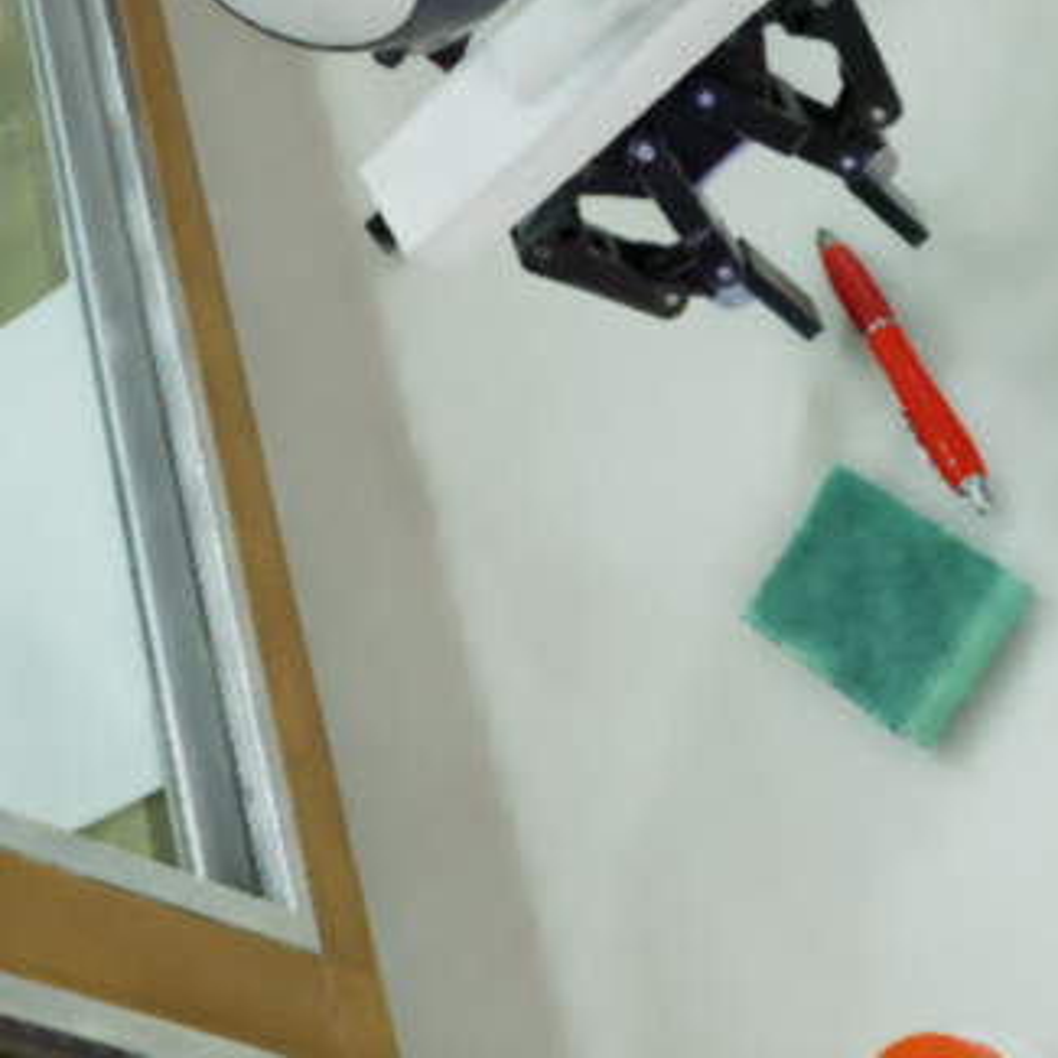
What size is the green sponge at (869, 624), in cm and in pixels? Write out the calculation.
True size ≈ 6.0 cm
Endpoints: (830, 683), (937, 524)
Size in pixels = √((937 - 830)² + (683 - 524)²) = 192 px
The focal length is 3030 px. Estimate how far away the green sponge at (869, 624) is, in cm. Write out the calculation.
Depth = focal length · true size / size in pixels = 3030 · 6.0 / 192 = 94.7 cm
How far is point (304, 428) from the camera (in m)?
1.162
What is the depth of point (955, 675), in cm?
93.5
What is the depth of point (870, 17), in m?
1.076
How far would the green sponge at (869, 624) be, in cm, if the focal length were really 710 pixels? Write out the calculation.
Depth = focal length · true size / size in pixels = 710 · 6.0 / 192 = 22.2 cm
